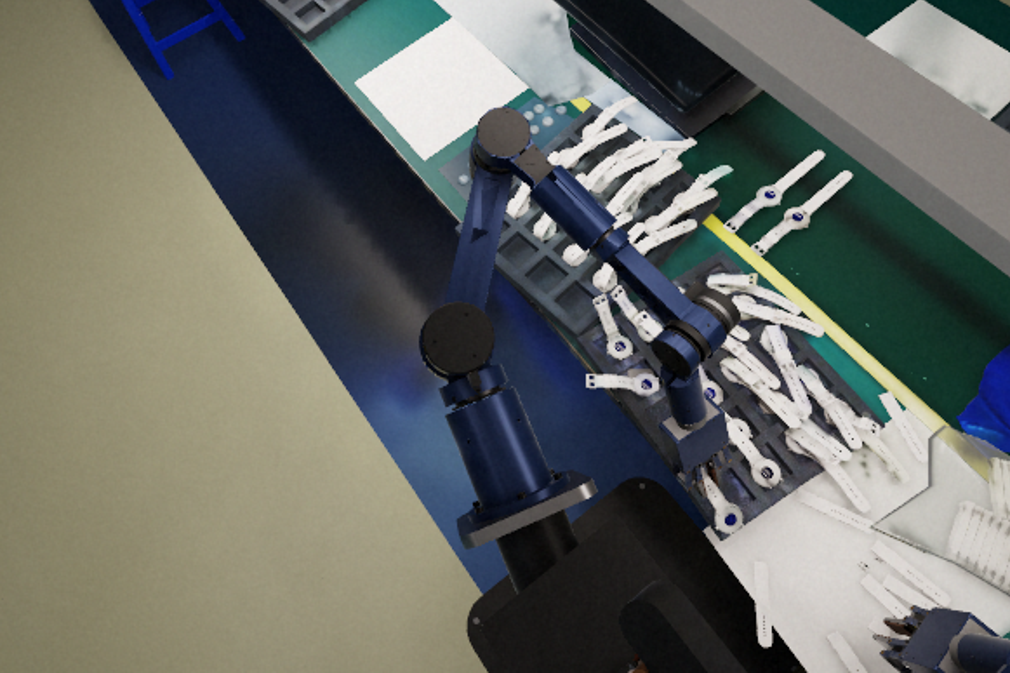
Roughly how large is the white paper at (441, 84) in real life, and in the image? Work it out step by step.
True size ≈ 29.4 cm
Endpoints: (389, 121), (490, 51)
Apparent size = √((490 − 389)² + (121 − 51)²) = 123 px
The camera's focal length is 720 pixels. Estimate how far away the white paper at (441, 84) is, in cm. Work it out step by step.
Distance = focal length × true size / apparent size = 720 × 29.4 / 123 = 172.1 cm
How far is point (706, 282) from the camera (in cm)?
136.1
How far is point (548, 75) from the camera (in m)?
1.644
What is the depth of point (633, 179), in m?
1.431
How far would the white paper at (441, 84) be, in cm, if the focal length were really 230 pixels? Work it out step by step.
Distance = focal length × true size / apparent size = 230 × 29.4 / 123 = 55.0 cm
